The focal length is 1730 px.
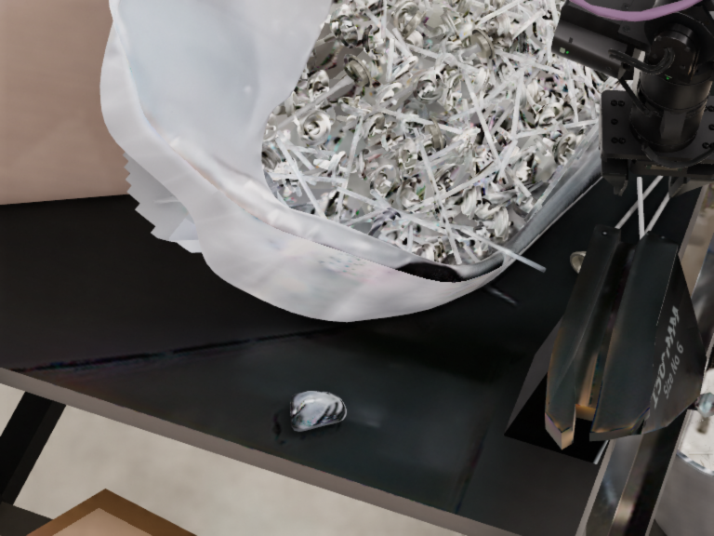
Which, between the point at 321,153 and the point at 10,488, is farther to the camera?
the point at 10,488

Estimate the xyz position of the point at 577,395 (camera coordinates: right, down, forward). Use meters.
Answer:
(0.170, 0.098, 1.335)

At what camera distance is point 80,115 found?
1.544 metres

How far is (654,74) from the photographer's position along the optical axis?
1354 mm

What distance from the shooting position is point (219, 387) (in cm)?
153.1

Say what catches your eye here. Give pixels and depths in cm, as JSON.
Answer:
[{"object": "translucent plastic bag", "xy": [209, 68], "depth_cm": 137.2}]

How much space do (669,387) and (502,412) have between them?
0.585 feet

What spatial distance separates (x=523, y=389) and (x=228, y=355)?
0.266 m

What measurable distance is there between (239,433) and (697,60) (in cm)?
50.9

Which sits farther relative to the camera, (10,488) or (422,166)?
(10,488)

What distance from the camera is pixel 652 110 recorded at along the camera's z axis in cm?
138.6

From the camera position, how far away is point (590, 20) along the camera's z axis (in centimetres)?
134.7

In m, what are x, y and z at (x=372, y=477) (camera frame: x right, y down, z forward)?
(0.013, 0.177, 1.468)

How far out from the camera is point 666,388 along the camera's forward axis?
1.354m

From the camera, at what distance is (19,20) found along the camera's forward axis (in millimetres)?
1434

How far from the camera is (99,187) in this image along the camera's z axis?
5.373 ft

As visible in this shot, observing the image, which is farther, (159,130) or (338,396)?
(338,396)

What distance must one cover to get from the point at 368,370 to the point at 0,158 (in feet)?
1.296
